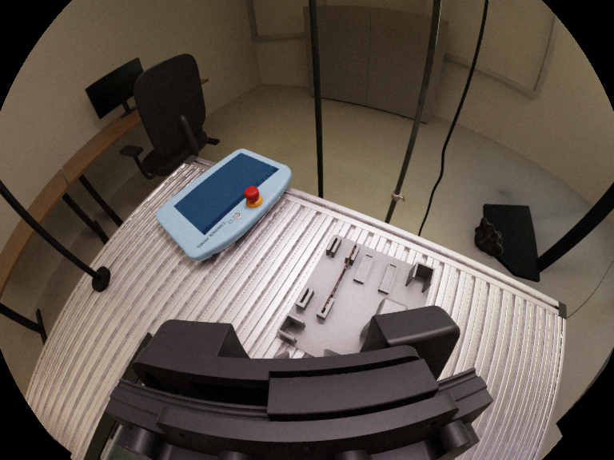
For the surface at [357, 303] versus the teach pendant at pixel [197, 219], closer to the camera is the surface at [357, 303].
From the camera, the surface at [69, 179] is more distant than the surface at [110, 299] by 0.576m.
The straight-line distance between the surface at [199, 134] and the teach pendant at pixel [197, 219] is 1.330m.
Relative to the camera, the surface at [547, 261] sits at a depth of 0.978m.
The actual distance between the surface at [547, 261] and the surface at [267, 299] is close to 1.931m.
